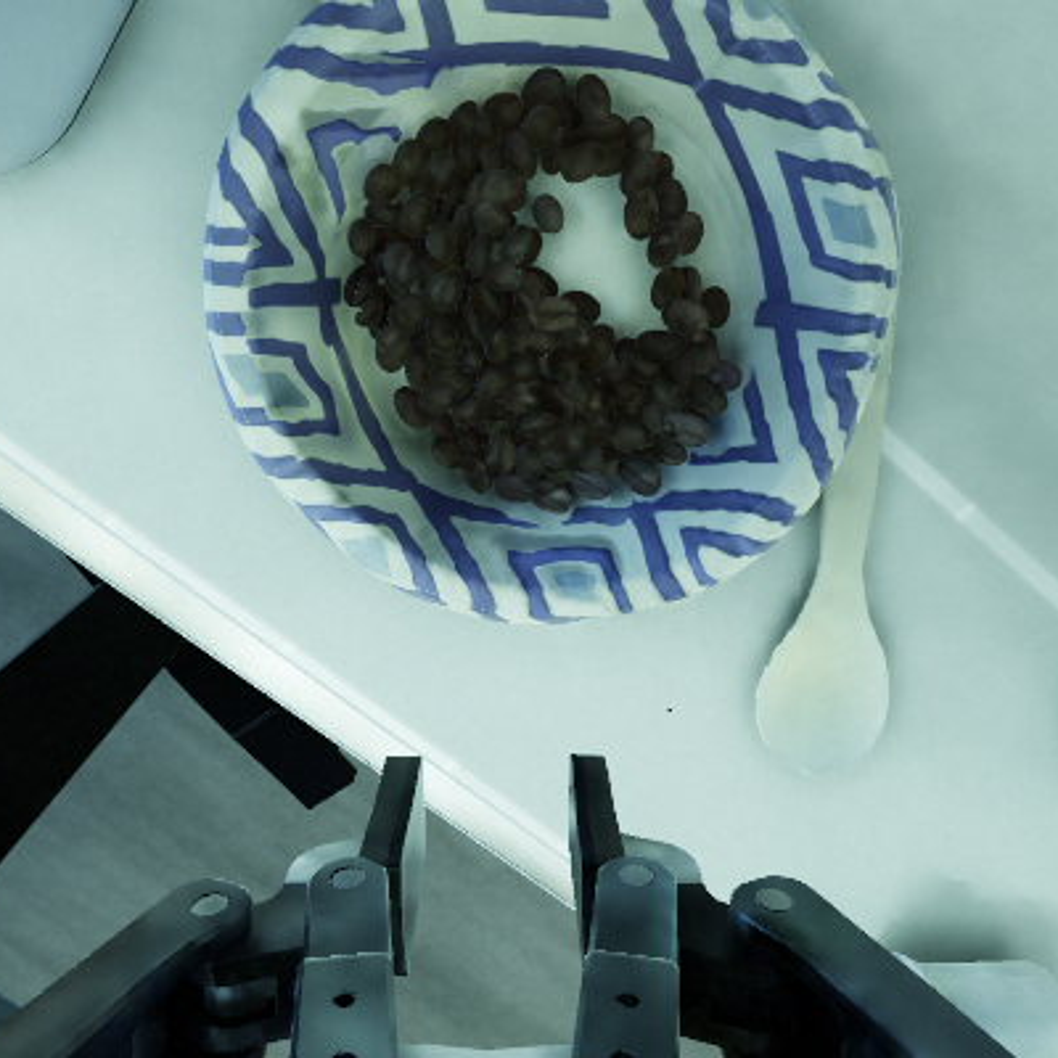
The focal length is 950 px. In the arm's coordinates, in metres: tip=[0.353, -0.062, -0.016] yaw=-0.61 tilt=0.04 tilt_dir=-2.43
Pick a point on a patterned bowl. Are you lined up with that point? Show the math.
Patterned bowl: at (361, 472)
Spot straight below the gripper: (506, 630)
Gap right in the picture ≈ -0.035 m
Gap up in the picture ≈ 0.052 m
Picture right, in the arm's axes = (cos(yaw), sin(yaw)) = (cos(-0.61), sin(-0.61)) = (0.820, -0.573)
Picture up, in the arm's axes = (-sin(yaw), cos(yaw)) = (0.573, 0.820)
Move = gap right · picture right + gap up · picture up = -0.035 · (0.820, -0.573) + 0.052 · (0.573, 0.820) = (0.001, 0.063) m
Target = tip + move = (0.353, -0.062) + (0.001, 0.063) = (0.354, 0.001) m
Length of the move = √(0.001² + 0.063²) = 0.063 m
Lined up (within 0.02 m)? 0.063 ≥ 0.02, so no
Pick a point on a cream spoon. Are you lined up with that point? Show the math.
Cream spoon: at (797, 707)
Spot straight below the gripper: (506, 630)
Gap right in the picture ≈ 0.083 m
Gap up in the picture ≈ -0.023 m
Picture right, in the arm's axes = (cos(yaw), sin(yaw)) = (cos(-0.61), sin(-0.61)) = (0.820, -0.573)
Picture up, in the arm's axes = (-sin(yaw), cos(yaw)) = (0.573, 0.820)
Move = gap right · picture right + gap up · picture up = 0.083 · (0.820, -0.573) + (-0.023) · (0.573, 0.820) = (0.055, -0.066) m
Target = tip + move = (0.353, -0.062) + (0.055, -0.066) = (0.408, -0.128) m
Length of the move = √(0.055² + (-0.066)²) = 0.086 m
Lined up (within 0.02 m)? 0.086 ≥ 0.02, so no
